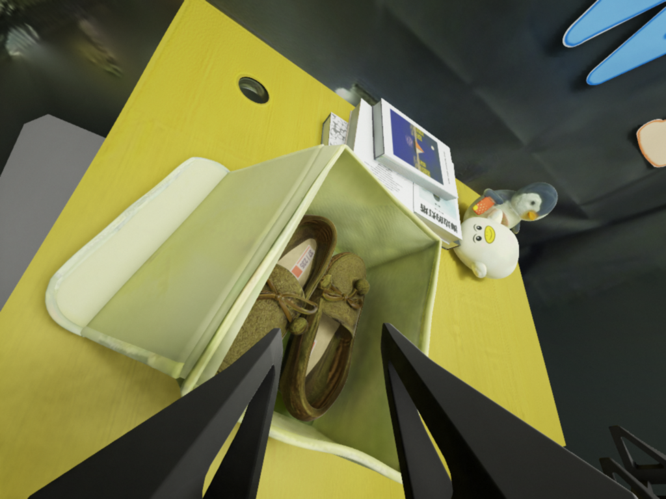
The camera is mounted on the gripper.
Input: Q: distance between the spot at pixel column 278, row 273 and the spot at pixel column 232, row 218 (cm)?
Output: 8.0 centimeters
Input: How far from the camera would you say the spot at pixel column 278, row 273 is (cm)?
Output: 29.3 centimeters
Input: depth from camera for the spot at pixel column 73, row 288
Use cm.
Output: 23.2 centimeters
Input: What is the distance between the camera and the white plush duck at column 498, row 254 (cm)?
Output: 62.1 centimeters
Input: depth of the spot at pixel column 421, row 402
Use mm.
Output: 62 millimeters
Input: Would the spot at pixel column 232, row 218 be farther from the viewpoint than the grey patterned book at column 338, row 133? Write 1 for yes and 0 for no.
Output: 0
